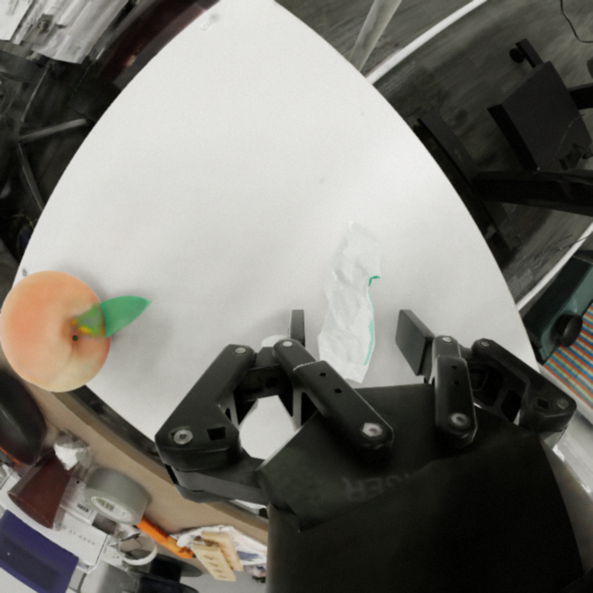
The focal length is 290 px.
- Is the wooden block near (224,550) set back farther from the camera than the point at (424,199)? Yes or no?
- yes
- I need to know which of the dark red cup near (42,507) and the peach near (58,310) is farther from the camera.
- That would be the dark red cup.
- what is distance between the wooden block near (224,550) and the stained white sheet near (249,547)
- Roughly 0.049 meters.
- Is the point at (542,363) more remote from the camera than the crumpled plastic wrapper near (352,271)? Yes or no?
- yes
- The stained white sheet near (249,547) vs the grey tape roll near (124,496): how much deeper into the scene is the first?
- Estimated 0.102 meters.
- Give me the range from the camera to the point at (232,15).
- 0.110 meters.
- Is the point at (408,228) out past 0.08 meters from the camera? Yes or no?
- yes
- Looking at this photo, what's the depth of the point at (110,278)?
- Approximately 0.162 meters.
